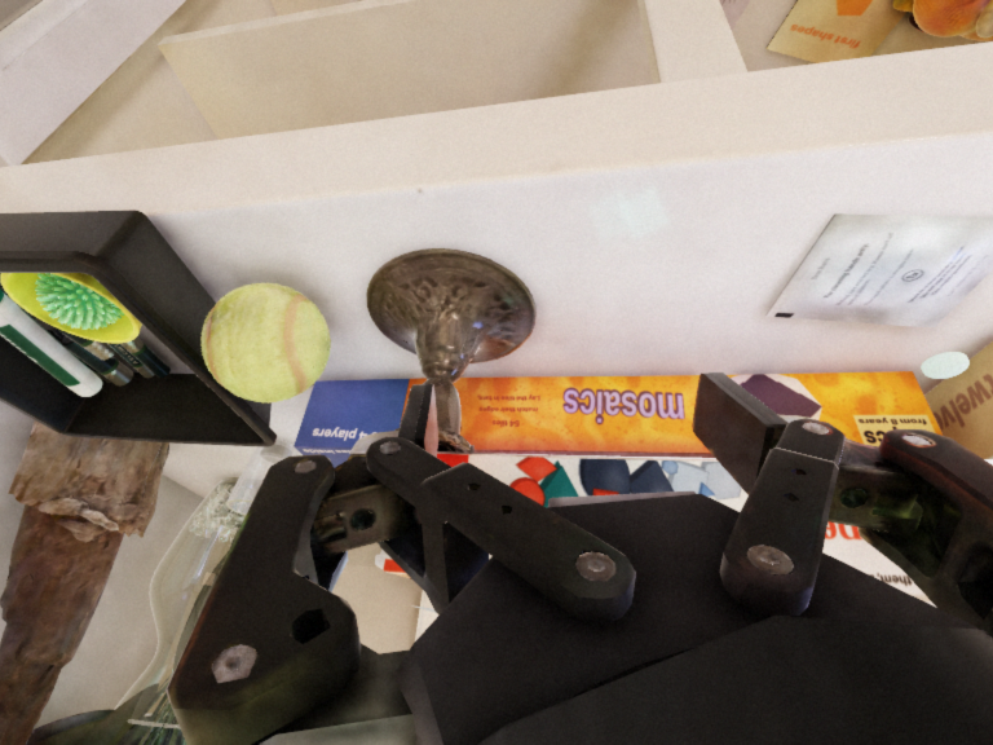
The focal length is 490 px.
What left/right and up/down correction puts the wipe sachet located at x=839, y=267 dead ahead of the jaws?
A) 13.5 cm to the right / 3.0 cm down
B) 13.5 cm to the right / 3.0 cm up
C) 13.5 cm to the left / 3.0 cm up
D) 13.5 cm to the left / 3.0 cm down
B
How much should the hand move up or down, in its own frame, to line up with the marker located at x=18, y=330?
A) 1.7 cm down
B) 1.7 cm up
A
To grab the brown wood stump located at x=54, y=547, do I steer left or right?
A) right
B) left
B
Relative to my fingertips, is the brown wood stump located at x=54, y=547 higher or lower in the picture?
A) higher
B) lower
B
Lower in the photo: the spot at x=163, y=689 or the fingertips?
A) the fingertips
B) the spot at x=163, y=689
B
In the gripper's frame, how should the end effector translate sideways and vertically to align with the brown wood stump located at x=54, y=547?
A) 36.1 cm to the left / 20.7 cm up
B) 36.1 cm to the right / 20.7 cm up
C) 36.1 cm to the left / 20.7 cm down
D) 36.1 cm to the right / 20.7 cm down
C
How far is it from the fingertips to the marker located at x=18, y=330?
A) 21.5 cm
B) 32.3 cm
B
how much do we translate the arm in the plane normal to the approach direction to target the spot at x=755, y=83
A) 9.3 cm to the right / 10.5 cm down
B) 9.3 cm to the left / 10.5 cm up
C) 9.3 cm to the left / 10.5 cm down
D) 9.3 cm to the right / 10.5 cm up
D
